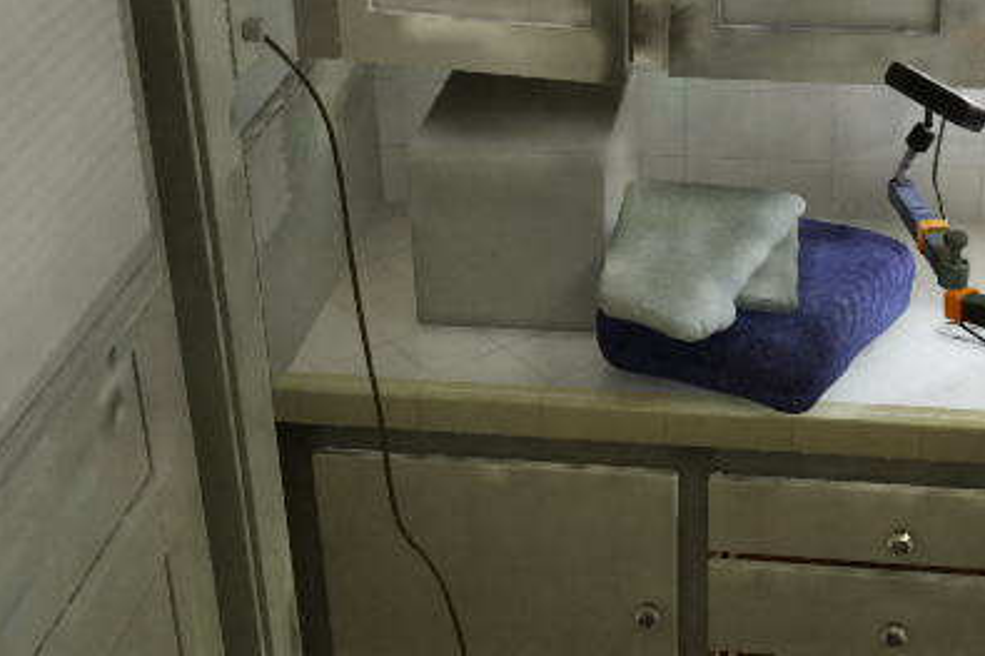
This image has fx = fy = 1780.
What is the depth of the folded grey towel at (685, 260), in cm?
225.3
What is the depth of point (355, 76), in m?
2.556
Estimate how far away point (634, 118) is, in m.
2.560
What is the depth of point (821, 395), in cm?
217.8
